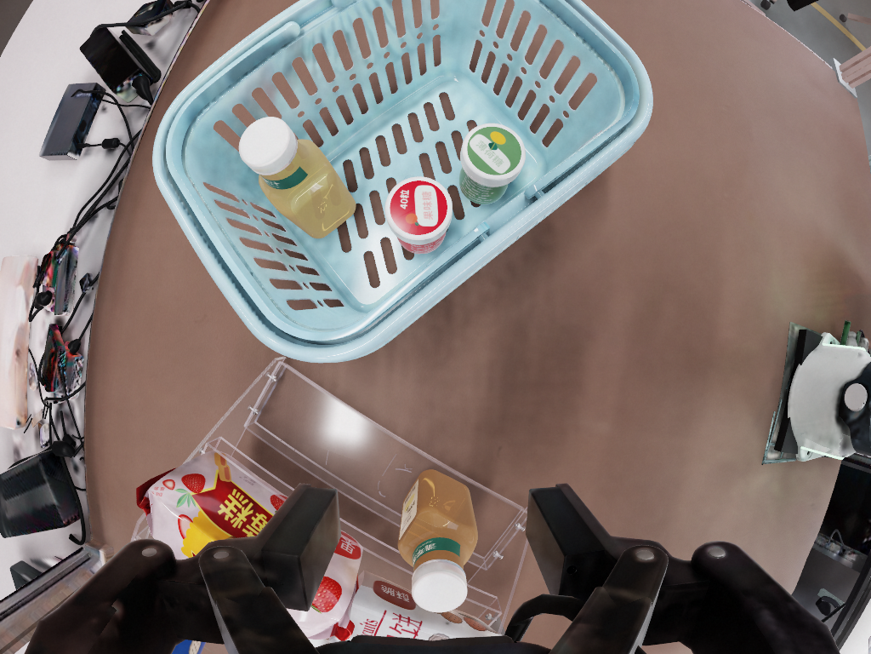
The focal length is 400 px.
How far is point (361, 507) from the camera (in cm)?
40.3
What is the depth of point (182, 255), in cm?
39.8
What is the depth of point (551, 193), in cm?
21.8
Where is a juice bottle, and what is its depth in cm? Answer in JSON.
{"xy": [426, 517], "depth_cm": 29.9}
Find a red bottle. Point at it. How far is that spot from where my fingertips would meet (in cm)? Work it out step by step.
Where the fingertips would meet: pixel (433, 501), depth ≈ 14.4 cm
Red bottle: pixel (427, 212), depth ≈ 31.3 cm
Ahead = object depth − fingertip depth = 31.3 − 14.4 = 16.9 cm
Right of the fingertips ≈ -0.6 cm
Down from the fingertips ≈ -15.8 cm
Total distance = √(ahead² + right² + down²) = √(16.9² + (-0.6)² + (-15.8)²) = 23.1 cm
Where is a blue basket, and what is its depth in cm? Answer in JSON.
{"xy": [424, 281], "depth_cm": 23.5}
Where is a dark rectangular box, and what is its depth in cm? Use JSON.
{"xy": [61, 140], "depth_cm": 38.2}
